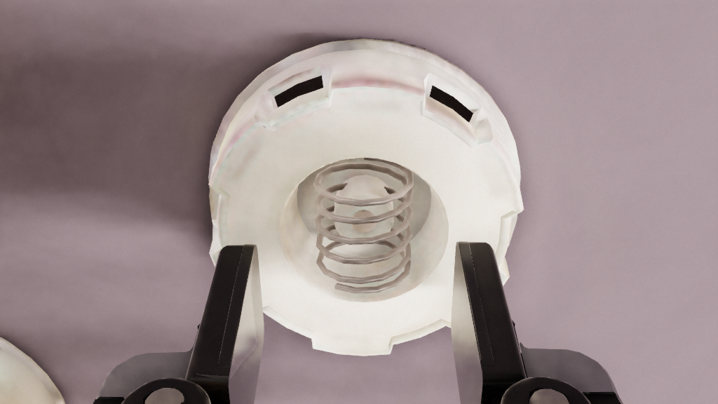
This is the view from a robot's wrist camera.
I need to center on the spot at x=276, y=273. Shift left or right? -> left
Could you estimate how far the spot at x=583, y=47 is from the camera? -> ~15.4 cm
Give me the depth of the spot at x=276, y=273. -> ~15.9 cm
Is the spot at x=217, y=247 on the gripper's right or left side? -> left
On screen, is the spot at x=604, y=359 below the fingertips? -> yes
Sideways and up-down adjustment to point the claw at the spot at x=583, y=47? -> right by 4.4 cm; up by 3.6 cm
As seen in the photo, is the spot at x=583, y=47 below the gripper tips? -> no
